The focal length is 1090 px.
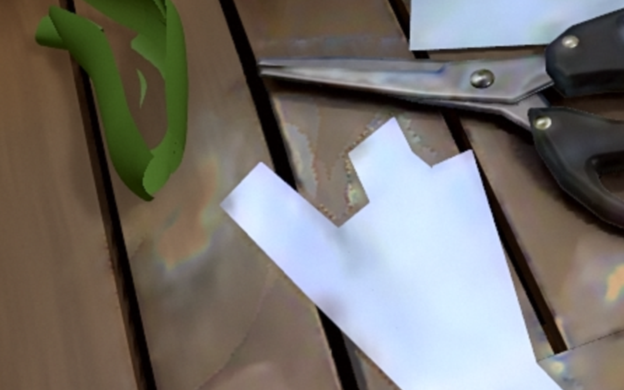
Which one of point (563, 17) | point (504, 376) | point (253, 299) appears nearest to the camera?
point (504, 376)

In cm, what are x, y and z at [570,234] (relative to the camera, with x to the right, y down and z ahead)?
(7.1, 1.1, 29.8)

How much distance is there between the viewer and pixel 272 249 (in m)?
0.31

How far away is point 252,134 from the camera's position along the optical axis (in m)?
0.34

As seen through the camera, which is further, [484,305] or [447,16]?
[447,16]

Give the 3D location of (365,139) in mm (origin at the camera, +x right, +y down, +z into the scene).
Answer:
(16, -17, 331)

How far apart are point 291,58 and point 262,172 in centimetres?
4.2

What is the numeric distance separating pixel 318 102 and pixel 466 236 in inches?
2.78

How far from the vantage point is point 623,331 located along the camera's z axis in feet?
0.91

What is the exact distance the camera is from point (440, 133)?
1.074 feet

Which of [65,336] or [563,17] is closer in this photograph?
[65,336]

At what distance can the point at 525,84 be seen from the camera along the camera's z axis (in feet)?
1.06

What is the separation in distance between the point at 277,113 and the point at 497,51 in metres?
0.07

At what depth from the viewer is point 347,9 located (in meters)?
0.36

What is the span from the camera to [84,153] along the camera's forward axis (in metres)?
0.35

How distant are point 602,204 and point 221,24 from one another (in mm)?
148

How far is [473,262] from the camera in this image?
29.8 centimetres
